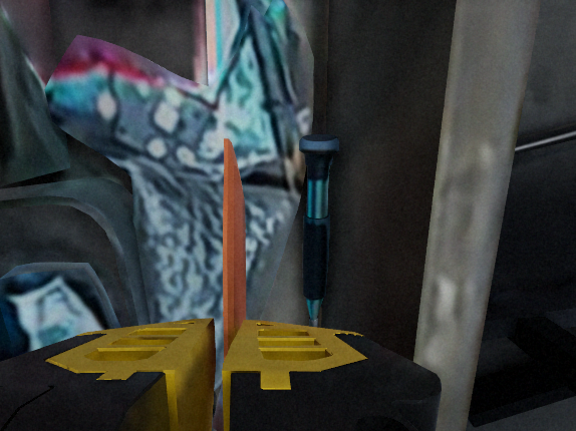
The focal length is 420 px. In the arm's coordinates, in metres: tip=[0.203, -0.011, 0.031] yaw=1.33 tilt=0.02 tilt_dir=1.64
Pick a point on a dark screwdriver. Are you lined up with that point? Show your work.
Dark screwdriver: at (315, 149)
Going straight down, the gripper lands at: (236, 253)
Offset right in the picture ≈ 0.036 m
Offset up in the picture ≈ 0.048 m
Picture right, in the arm's axes = (cos(yaw), sin(yaw)) = (cos(1.33), sin(1.33)) = (0.238, 0.971)
Picture up, in the arm's axes = (-sin(yaw), cos(yaw)) = (-0.971, 0.238)
Move = offset right × picture right + offset up × picture up = 0.036 × (0.238, 0.971) + 0.048 × (-0.971, 0.238) = (-0.038, 0.046) m
New position = tip + move = (0.203, -0.011) + (-0.038, 0.046) = (0.165, 0.035) m
Length of the move = √((-0.038)² + 0.046²) = 0.060 m
Lined up (within 0.02 m)? 0.060 ≥ 0.02, so no
